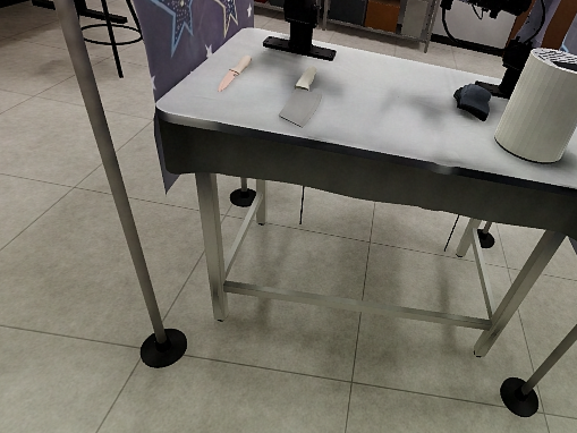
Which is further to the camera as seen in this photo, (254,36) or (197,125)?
(254,36)

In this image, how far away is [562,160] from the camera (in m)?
0.76

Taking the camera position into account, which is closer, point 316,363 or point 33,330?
point 316,363

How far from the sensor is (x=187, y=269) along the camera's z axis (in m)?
1.48

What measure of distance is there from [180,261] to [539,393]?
1284 mm

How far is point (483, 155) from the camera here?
2.467 ft

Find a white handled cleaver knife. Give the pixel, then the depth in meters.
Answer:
(295, 112), 0.825 meters

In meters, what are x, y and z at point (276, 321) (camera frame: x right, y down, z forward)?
(-0.021, 0.338, 1.320)

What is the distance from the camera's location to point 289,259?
4.992ft

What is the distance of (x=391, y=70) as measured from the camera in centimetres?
107.3

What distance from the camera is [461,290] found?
55.27 inches

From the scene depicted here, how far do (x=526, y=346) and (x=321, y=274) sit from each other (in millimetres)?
777

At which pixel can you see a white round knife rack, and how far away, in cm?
(539, 126), 69.0 cm

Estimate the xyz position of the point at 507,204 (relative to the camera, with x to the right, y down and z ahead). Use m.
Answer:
(0.465, -0.025, 0.741)

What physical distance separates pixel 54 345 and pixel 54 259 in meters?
0.34

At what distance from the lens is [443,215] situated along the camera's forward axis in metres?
1.73

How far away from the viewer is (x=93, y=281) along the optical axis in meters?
1.44

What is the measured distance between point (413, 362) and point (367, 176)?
728 mm

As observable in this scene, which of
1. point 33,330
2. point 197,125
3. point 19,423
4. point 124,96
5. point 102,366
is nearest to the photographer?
point 197,125
